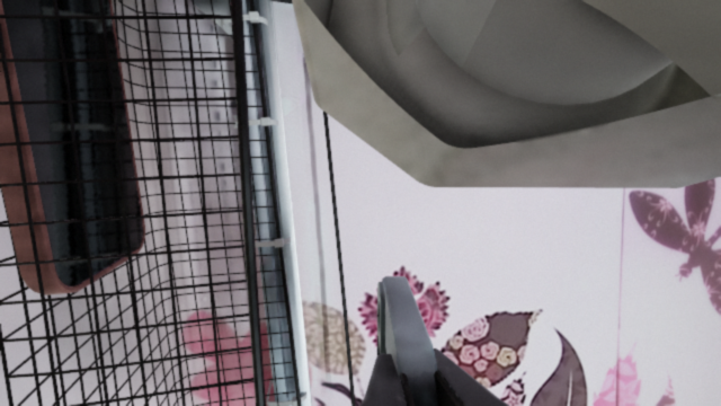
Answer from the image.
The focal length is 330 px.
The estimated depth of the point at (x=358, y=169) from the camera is 30 centimetres.
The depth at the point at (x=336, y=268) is 31 centimetres.
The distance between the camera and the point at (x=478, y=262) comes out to 32 centimetres.
